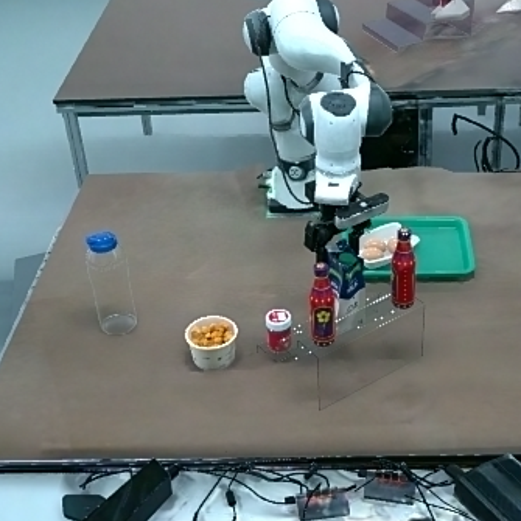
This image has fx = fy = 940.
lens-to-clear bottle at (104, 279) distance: 6.9 feet
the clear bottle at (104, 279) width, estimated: 0.3 feet
